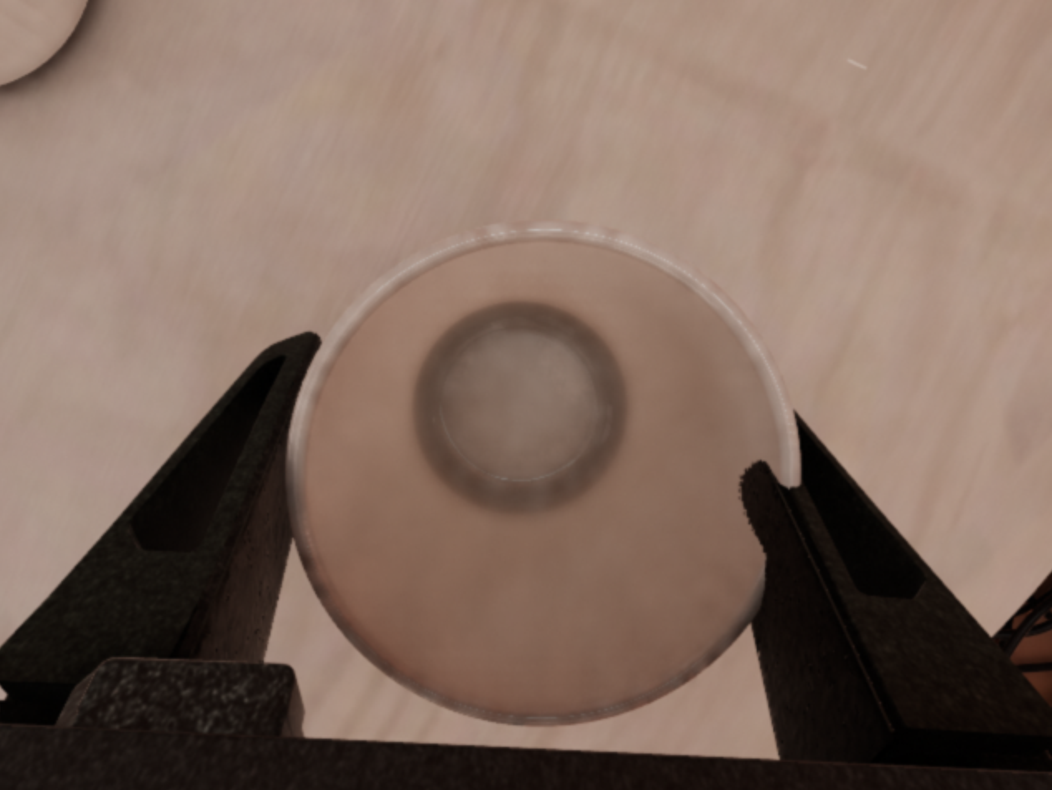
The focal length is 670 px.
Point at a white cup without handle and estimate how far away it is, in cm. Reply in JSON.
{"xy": [453, 460], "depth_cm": 19.1}
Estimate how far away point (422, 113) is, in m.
0.210
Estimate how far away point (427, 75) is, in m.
0.209
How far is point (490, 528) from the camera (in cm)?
17.0
